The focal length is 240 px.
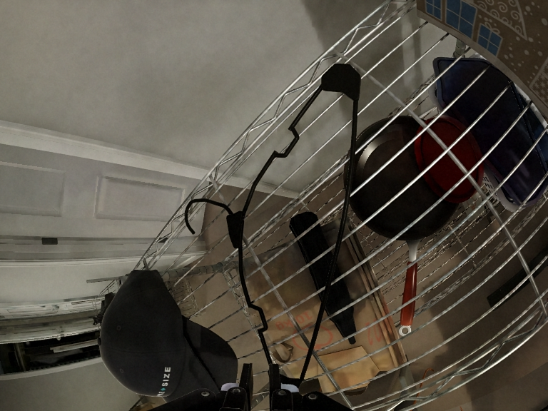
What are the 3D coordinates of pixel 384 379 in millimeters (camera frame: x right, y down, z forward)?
(503, 793, 817)

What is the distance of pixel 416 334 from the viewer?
0.952 meters

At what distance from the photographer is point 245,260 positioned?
63.8cm

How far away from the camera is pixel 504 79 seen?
245 mm

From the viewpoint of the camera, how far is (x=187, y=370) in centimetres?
26.4

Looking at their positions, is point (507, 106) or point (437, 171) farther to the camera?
point (437, 171)

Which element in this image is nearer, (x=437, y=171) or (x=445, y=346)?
(x=437, y=171)

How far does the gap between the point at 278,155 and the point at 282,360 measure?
0.547 meters

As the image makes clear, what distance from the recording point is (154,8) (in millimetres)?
245

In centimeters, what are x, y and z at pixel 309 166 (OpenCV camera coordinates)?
(15.5, -17.0, 103.7)

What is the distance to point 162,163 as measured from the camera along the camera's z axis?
589 mm

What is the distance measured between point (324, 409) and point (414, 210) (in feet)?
1.478

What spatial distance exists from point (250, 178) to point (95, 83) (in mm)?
664

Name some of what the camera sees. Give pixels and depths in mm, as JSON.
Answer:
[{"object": "wire rack", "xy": [486, 200], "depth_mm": 158}, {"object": "black clothes hanger", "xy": [347, 80], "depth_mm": 227}, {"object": "dark baseball cap", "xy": [155, 336], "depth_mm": 261}]

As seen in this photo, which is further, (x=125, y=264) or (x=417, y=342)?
(x=125, y=264)

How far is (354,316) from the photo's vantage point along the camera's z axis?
0.476 meters

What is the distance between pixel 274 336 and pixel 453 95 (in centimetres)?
67.5

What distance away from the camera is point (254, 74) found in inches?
18.28
